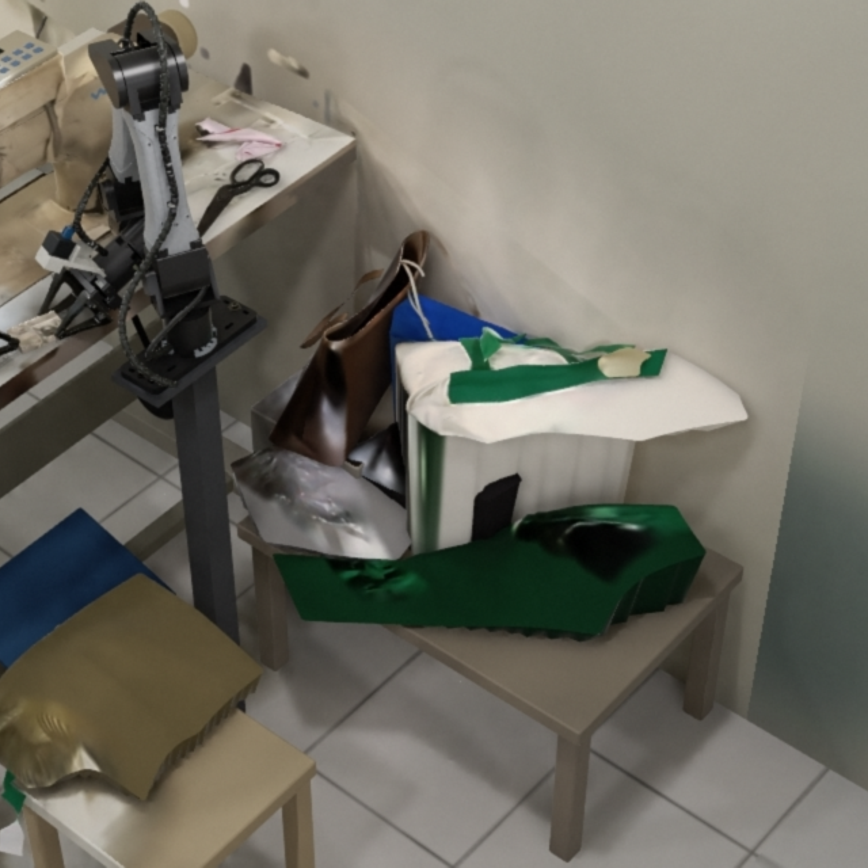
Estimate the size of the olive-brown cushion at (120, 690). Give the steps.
Actual span: about 35.0 cm
Edges: (24, 784), (200, 612)
Span in pixels = sqrt((200 - 24)^2 + (784 - 612)^2) = 246 px
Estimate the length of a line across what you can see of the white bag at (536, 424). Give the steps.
Actual span: about 45.3 cm
Edges: (401, 449), (729, 389)
Span in pixels = sqrt((729 - 401)^2 + (449 - 389)^2) = 333 px
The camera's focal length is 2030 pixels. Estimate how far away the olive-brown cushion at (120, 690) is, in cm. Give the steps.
Depth = focal length * actual span / span in pixels = 2030 * 35.0 / 246 = 288.8 cm
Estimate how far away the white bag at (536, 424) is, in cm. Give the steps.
Depth = focal length * actual span / span in pixels = 2030 * 45.3 / 333 = 276.2 cm
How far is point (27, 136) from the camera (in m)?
2.752
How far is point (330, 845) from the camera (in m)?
2.998
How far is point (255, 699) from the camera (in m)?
3.214
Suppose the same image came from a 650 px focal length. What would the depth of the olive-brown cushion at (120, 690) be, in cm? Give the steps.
Depth = focal length * actual span / span in pixels = 650 * 35.0 / 246 = 92.5 cm
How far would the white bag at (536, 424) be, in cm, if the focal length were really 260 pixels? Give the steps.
Depth = focal length * actual span / span in pixels = 260 * 45.3 / 333 = 35.4 cm
